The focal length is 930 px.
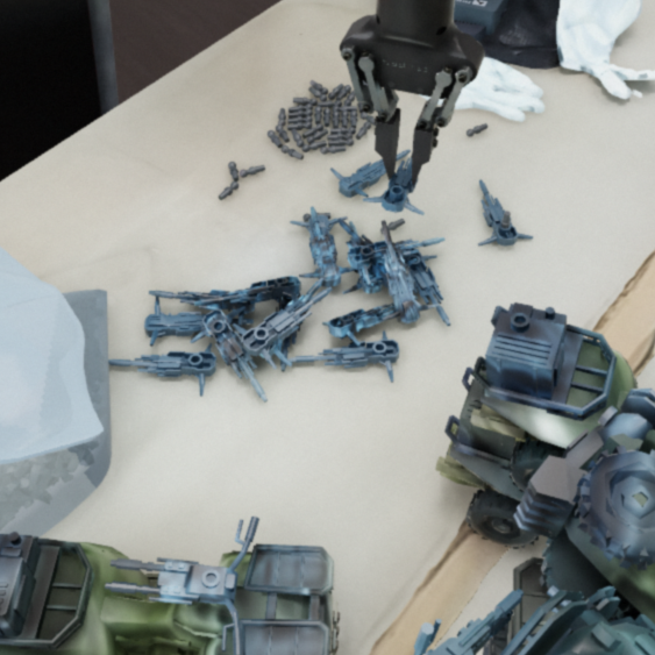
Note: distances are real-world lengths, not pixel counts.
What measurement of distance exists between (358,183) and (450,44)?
22.1 cm

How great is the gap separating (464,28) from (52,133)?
44.2 centimetres

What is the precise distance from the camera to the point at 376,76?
2.019ft

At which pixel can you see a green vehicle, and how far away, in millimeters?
[183, 633], 489 millimeters

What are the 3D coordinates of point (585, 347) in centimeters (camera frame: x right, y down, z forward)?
(14.1, 1.1, 50.4)

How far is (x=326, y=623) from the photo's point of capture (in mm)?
494

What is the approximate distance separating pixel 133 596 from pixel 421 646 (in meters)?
0.254

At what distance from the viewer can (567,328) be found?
0.503 meters

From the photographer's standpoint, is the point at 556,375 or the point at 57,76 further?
the point at 57,76

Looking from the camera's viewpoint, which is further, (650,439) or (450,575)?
(450,575)

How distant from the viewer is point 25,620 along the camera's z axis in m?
0.477

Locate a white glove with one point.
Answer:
(592, 28)

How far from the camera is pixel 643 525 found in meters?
0.345

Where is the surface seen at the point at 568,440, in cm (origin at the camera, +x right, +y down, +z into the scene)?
(12.4, 5.8, 47.4)

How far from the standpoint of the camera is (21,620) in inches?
18.59

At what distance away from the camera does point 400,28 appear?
570mm

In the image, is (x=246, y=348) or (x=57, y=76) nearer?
(x=246, y=348)

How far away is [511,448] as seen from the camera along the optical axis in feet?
1.733

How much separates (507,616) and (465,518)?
0.210m
